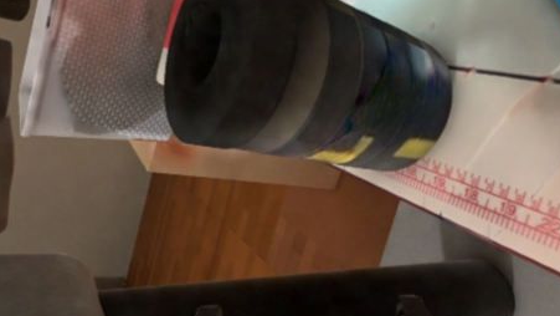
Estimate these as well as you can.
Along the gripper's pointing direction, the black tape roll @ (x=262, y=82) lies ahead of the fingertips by 5.4 cm.
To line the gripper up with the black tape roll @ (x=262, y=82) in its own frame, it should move 2.1 cm left and 8.7 cm up.
